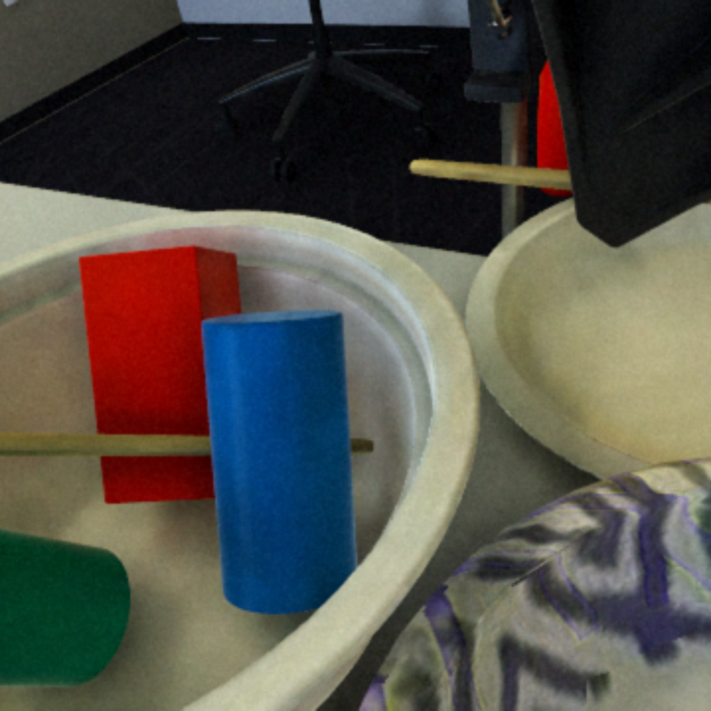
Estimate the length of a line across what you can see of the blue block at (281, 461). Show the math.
True size ≈ 6.0 cm
Edges: (271, 312), (292, 612)
Size in pixels = √((292 − 271)² + (612 − 312)²) = 301 px
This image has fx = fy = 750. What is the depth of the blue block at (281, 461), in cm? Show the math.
Distance from the camera = focal length × true size ÷ size in pixels = 750 × 6.0 ÷ 301 = 15.0 cm
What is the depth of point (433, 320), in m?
0.157
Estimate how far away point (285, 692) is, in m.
0.101
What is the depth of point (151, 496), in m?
0.179
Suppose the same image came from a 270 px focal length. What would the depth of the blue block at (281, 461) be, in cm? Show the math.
Distance from the camera = focal length × true size ÷ size in pixels = 270 × 6.0 ÷ 301 = 5.4 cm
